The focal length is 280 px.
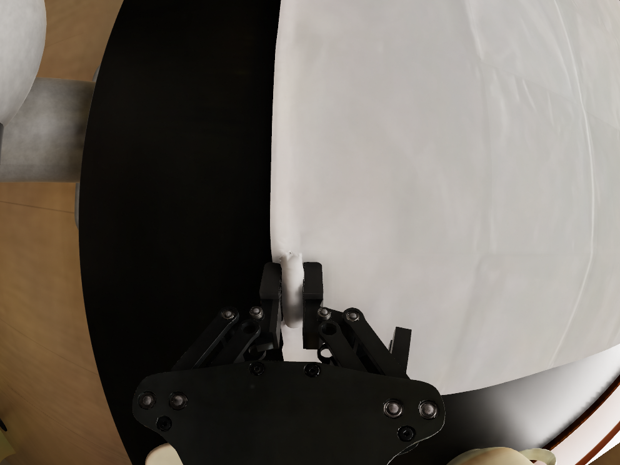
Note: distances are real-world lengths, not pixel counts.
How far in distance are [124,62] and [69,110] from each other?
10.48 inches

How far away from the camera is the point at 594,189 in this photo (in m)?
0.12

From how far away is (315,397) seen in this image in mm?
67

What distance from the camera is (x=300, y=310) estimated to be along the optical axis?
0.353 feet

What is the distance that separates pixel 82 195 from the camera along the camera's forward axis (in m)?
0.13

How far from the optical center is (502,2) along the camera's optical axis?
0.347ft

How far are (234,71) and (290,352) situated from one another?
0.15 m

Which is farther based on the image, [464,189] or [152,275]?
[152,275]

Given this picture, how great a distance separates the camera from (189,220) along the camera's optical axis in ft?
0.44

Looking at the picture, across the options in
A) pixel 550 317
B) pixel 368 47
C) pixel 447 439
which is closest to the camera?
pixel 368 47

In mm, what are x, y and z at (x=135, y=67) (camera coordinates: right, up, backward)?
(-102, 97, -121)

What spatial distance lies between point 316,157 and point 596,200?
19.5 centimetres

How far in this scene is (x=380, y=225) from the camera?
118 millimetres

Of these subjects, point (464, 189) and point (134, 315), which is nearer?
point (464, 189)

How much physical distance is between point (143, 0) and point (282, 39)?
111 millimetres

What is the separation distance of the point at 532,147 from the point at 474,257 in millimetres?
73

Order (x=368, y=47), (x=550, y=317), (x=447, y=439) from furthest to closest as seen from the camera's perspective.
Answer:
(x=447, y=439) > (x=550, y=317) > (x=368, y=47)

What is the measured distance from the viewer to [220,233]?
135mm

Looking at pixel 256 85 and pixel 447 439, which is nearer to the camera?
pixel 256 85

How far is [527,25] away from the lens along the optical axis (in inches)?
4.26

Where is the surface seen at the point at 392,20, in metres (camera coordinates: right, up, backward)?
(0.042, 0.108, -0.109)

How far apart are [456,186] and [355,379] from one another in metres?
0.10

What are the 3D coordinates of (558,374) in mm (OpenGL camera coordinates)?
(216, -123, -153)
